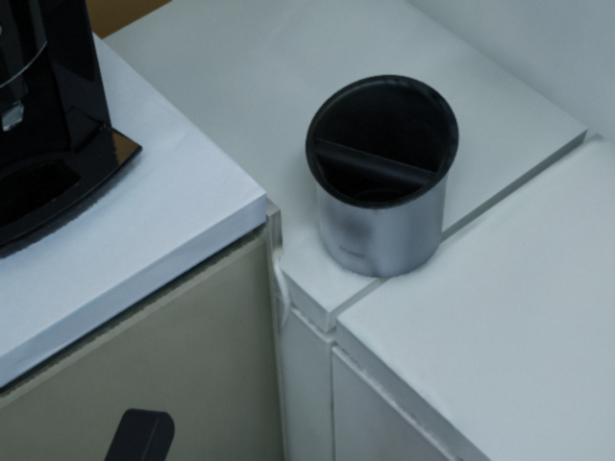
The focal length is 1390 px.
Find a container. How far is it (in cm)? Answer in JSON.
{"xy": [372, 124], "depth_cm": 163.8}
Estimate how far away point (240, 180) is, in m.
1.573
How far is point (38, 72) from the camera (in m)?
1.463
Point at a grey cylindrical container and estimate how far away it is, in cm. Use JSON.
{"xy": [351, 243], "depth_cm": 159.9}
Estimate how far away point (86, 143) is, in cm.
156.5
